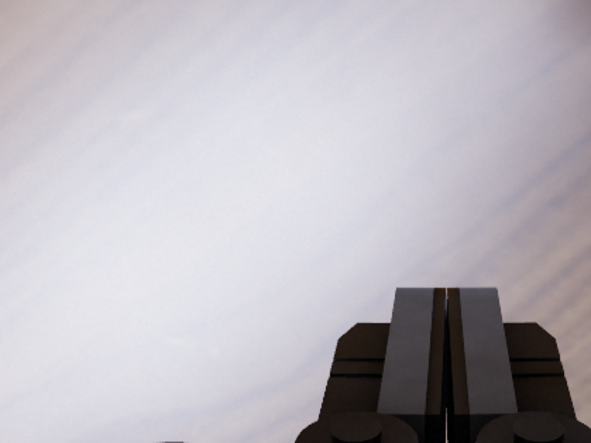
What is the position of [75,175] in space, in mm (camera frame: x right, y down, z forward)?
(-45, -10, 238)

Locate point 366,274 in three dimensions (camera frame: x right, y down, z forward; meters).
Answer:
(0.015, 0.011, 0.236)

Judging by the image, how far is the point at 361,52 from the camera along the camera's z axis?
0.709 ft

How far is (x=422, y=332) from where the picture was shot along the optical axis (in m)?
0.13

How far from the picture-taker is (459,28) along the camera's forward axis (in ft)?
0.69

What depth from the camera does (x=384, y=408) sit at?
0.381ft

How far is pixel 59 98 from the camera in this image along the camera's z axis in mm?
232

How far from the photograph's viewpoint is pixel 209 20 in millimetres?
219

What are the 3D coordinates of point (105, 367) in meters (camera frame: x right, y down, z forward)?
(-0.042, 0.033, 0.257)

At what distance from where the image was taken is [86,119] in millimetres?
233

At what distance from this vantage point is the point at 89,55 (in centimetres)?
22.7

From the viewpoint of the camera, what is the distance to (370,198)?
0.750ft
